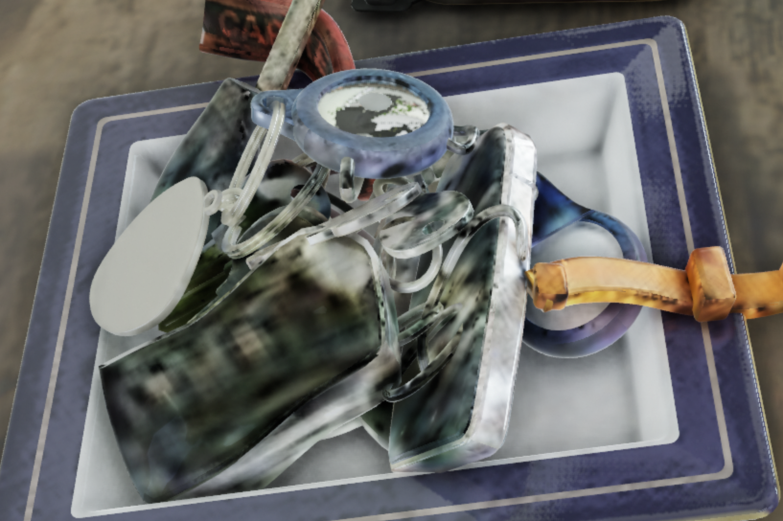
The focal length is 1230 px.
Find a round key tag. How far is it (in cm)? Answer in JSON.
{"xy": [340, 104], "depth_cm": 27.7}
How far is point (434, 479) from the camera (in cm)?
25.5
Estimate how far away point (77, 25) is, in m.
0.391
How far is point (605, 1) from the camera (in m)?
0.364
